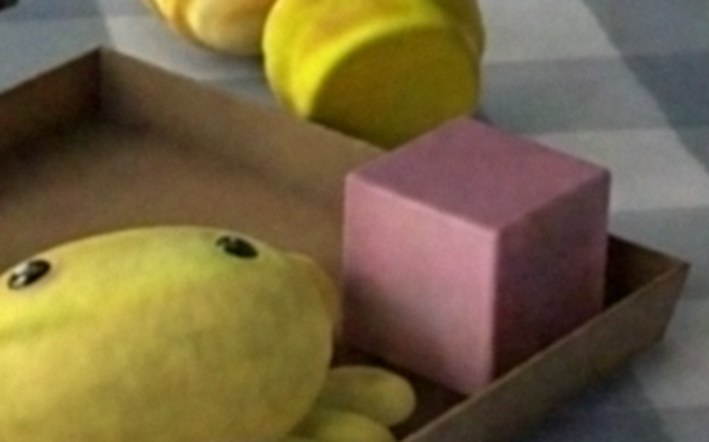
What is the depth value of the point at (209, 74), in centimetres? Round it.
88cm.

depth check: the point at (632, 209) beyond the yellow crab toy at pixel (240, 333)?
Yes.

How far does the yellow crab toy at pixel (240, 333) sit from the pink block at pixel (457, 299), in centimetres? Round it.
7cm.

